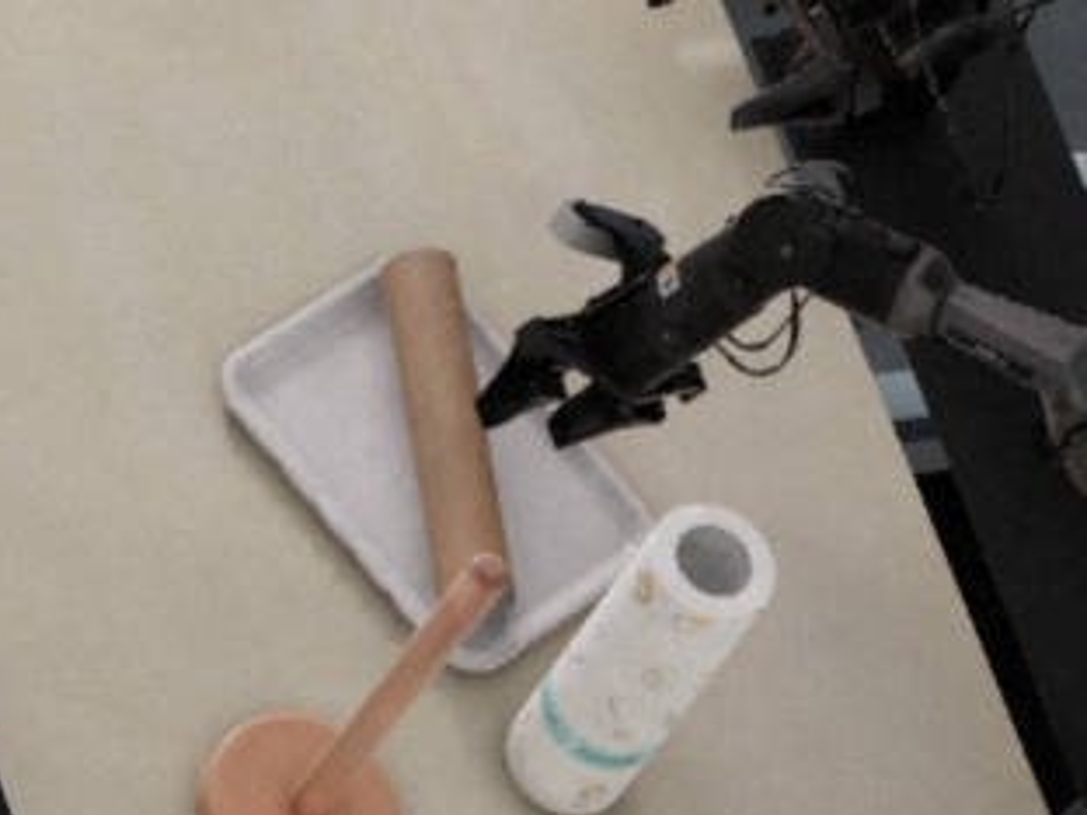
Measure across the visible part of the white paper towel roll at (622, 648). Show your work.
Physical size ~ 8.2 cm
Opposite edges: (585, 620), (692, 700)
Size in pixels = sqrt((692 - 585)**2 + (700 - 620)**2) = 134 px
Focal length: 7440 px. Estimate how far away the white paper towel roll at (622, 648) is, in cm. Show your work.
Distance = focal length * physical size / size in pixels = 7440 * 8.2 / 134 = 455.3 cm
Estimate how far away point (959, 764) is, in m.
4.76
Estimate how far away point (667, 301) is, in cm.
457.4
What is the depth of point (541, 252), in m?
4.85
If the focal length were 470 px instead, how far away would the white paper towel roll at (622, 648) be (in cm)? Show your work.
Distance = focal length * physical size / size in pixels = 470 * 8.2 / 134 = 28.8 cm
